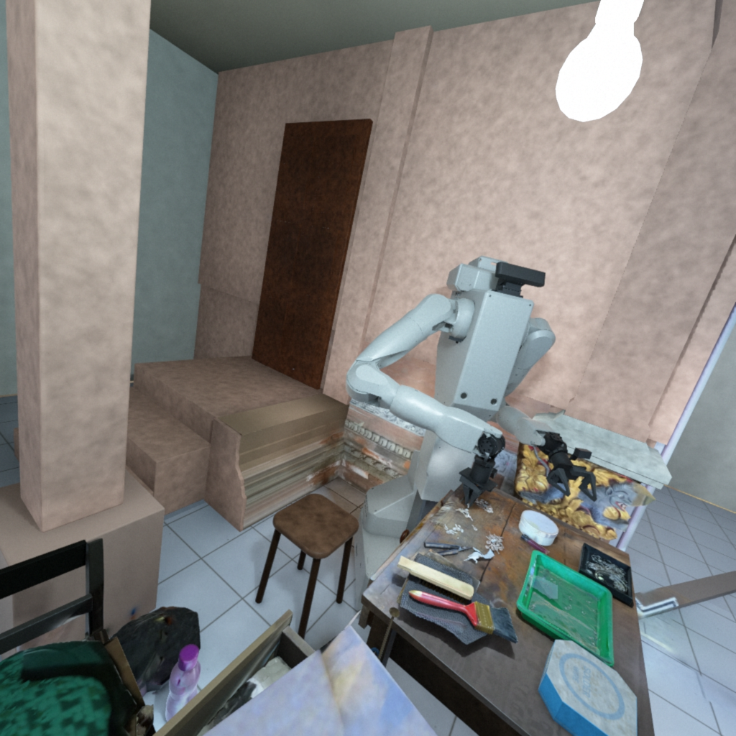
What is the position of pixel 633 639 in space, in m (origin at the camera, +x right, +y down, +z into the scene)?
(0.583, 0.596, 0.761)

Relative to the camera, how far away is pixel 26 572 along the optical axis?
77.3 cm

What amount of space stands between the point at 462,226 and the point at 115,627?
94.80 inches

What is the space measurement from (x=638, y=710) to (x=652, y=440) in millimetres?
1369

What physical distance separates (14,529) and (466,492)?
54.15 inches

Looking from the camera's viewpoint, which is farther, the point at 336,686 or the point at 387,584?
the point at 387,584

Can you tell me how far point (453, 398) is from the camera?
1.30m

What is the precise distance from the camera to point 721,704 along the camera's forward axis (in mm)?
1518

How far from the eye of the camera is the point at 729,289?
1434 millimetres

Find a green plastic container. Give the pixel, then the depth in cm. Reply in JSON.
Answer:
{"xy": [607, 614], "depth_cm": 77.1}

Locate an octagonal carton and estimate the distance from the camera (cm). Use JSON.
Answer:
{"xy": [578, 683], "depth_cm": 59.5}

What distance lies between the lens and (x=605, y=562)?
0.97 meters

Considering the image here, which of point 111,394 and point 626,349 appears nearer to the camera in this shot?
point 111,394

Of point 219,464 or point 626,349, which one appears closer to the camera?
point 626,349

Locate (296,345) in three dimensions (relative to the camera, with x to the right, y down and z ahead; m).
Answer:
(-0.566, -0.179, 2.747)

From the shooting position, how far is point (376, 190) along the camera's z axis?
224.1 cm

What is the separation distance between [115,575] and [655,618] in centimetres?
263.8

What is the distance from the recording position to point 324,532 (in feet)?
4.52

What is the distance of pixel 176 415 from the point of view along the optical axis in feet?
7.04
